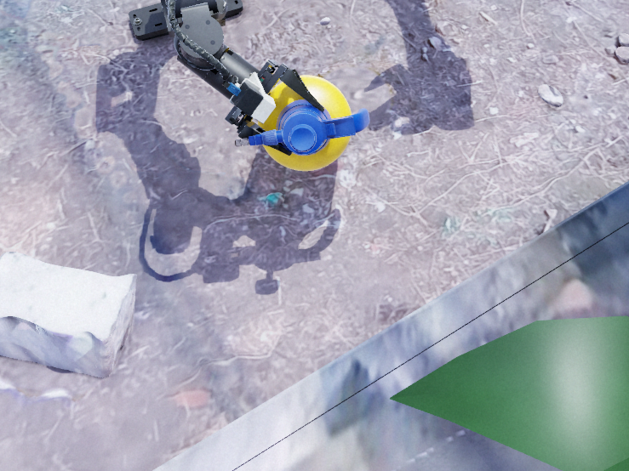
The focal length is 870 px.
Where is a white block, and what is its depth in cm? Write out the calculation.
Location: (8, 305)
Edges: (43, 364), (61, 266)
Span in the image = √((61 − 43)² + (364 − 266)²) = 100 px
Physical span ≈ 13.7 cm
Depth = focal length × physical span ÷ span in the image = 870 × 13.7 ÷ 100 = 119.2 cm
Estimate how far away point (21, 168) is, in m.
1.423
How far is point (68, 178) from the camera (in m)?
1.404
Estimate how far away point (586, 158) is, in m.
1.344
